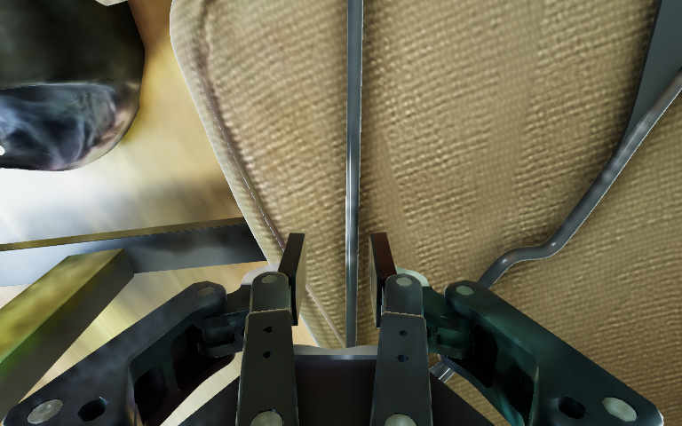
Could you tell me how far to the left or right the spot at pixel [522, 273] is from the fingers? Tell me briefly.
About 9.3 centimeters to the right.
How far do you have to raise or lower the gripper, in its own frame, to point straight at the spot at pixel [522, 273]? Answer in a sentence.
The gripper should go 2.1 centimeters down.
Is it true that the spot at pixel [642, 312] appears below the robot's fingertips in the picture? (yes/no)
Yes.
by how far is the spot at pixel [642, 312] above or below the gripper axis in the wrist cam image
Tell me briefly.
Just 4.4 centimeters down.
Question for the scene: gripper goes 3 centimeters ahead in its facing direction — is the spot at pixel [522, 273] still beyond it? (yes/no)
No
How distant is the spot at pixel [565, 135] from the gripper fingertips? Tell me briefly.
Estimated at 11.1 centimeters.
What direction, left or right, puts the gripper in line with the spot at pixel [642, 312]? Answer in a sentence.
The answer is right.
